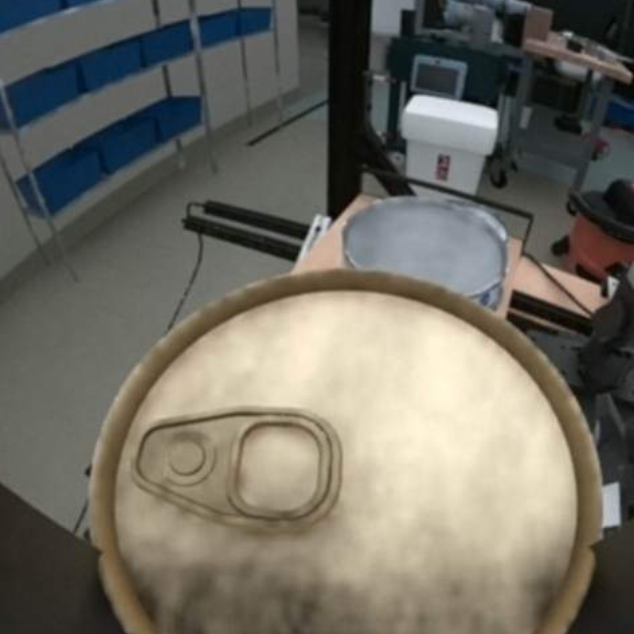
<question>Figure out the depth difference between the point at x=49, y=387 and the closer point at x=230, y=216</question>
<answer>76.8 centimeters</answer>
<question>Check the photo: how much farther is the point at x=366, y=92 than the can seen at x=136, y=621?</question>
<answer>35.9 centimeters</answer>
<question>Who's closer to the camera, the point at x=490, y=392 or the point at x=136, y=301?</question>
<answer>The point at x=490, y=392</answer>
